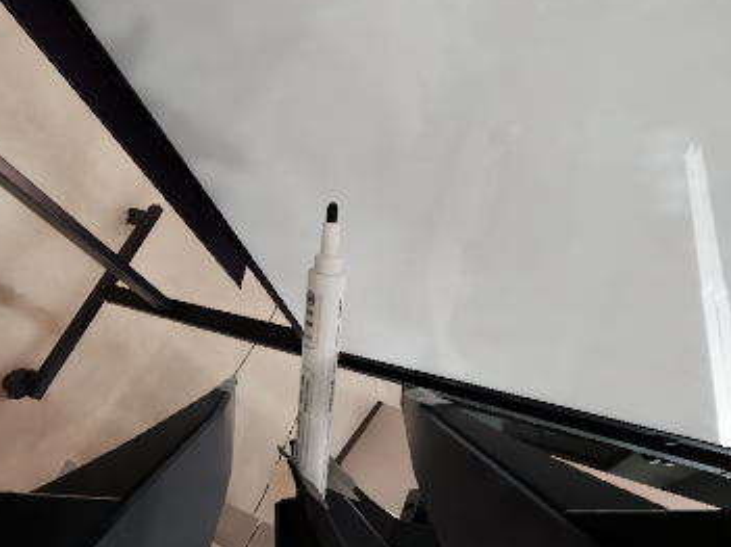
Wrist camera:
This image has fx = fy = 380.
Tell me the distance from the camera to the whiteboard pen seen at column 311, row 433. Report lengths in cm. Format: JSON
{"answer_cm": 15.6}

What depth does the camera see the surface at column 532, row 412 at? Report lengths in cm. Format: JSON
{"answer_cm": 51.3}

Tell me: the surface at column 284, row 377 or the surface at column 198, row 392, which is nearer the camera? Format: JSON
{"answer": "surface at column 198, row 392"}

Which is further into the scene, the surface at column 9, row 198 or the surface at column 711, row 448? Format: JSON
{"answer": "surface at column 9, row 198"}

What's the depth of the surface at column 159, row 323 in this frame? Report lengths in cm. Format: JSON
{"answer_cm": 107.4}

